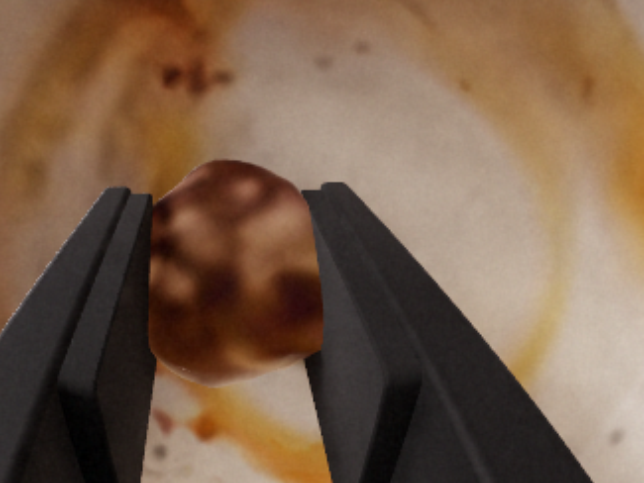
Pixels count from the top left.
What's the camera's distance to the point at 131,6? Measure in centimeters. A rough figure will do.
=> ~9 centimetres
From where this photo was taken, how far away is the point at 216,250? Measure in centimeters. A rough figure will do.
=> ~6 centimetres
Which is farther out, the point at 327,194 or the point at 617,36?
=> the point at 617,36
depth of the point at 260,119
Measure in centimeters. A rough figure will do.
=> ~11 centimetres
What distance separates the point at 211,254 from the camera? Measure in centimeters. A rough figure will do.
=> ~6 centimetres
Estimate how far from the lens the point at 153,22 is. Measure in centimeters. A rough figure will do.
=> ~10 centimetres
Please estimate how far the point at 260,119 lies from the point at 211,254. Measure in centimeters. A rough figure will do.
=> ~6 centimetres
